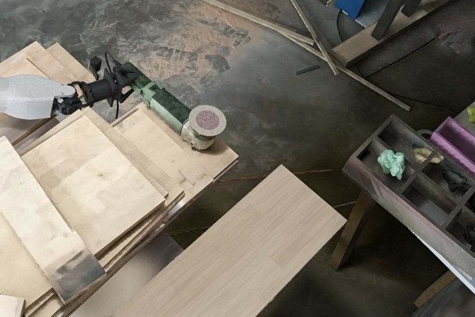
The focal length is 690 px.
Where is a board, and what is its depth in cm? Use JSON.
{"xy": [6, 166], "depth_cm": 156.2}
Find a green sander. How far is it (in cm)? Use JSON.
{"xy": [198, 133], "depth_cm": 180.9}
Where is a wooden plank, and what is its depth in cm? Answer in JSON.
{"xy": [362, 47], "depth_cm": 339.1}
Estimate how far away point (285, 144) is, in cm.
308.0
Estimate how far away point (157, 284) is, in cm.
166.3
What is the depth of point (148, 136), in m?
1.864
